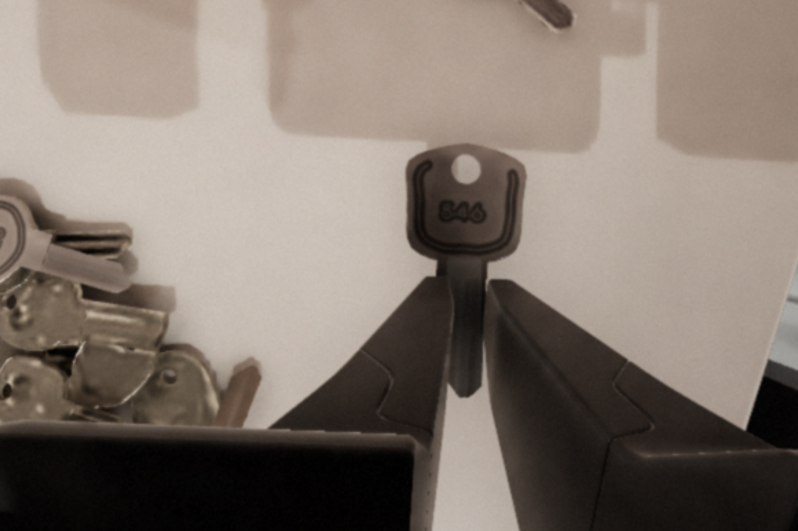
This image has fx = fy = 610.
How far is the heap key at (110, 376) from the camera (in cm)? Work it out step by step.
Actual size ~ 1.9 cm
Edge pixels: (71, 371), (145, 382)
Size in pixels = sqrt((145 - 71)**2 + (382 - 371)**2) = 75 px
Distance = focal length * actual size / size in pixels = 610 * 1.9 / 75 = 15.5 cm
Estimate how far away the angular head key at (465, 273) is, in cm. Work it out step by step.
Actual size ~ 4.6 cm
Edge pixels: (465, 143), (465, 397)
Size in pixels = 397 - 143 = 254 px
Distance = focal length * actual size / size in pixels = 610 * 4.6 / 254 = 11.0 cm
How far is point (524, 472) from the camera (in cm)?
8.1
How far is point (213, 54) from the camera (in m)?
0.158
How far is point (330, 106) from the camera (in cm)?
15.6
